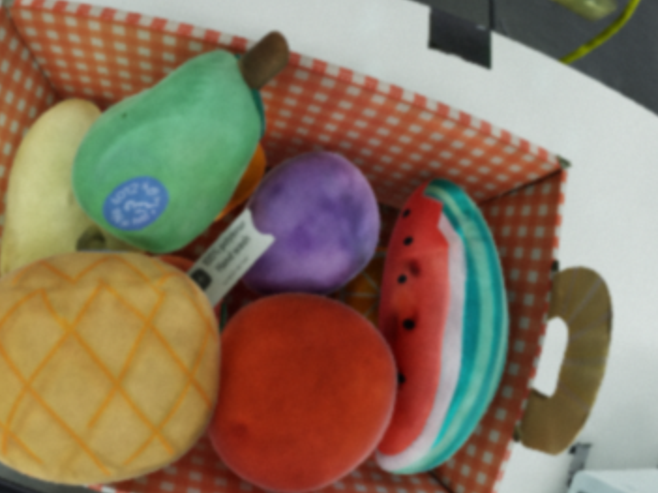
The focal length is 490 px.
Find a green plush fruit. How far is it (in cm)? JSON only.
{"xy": [130, 156], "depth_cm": 15.1}
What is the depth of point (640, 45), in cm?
126.7
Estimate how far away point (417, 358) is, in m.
0.184
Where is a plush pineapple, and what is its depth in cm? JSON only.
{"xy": [135, 340], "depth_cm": 13.4}
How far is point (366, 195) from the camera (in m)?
0.209
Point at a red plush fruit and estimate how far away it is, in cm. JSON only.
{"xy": [329, 373], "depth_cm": 15.8}
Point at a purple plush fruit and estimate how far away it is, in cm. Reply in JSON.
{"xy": [302, 190], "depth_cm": 19.4}
